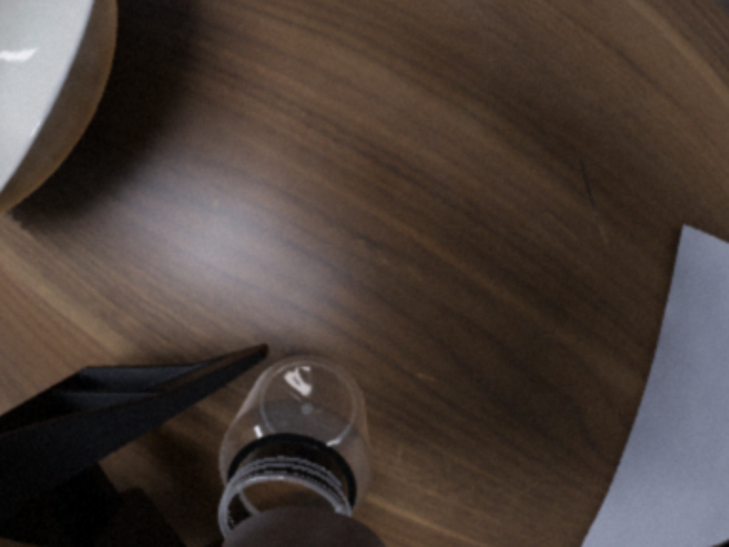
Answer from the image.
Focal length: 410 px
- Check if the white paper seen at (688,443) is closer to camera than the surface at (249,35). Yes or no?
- no
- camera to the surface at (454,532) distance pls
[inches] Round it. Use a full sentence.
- The surface at (454,532) has a depth from the camera of 7in.
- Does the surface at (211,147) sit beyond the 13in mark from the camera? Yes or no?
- no
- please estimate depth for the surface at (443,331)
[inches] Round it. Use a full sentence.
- Looking through the camera, the surface at (443,331) is about 6in away.
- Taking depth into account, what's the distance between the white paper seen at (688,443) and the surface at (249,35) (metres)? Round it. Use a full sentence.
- The estimated distance from the surface at (249,35) to the white paper seen at (688,443) is 0.31m.
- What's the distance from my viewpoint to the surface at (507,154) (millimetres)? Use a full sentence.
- The surface at (507,154) lies at roughly 158mm from the camera.
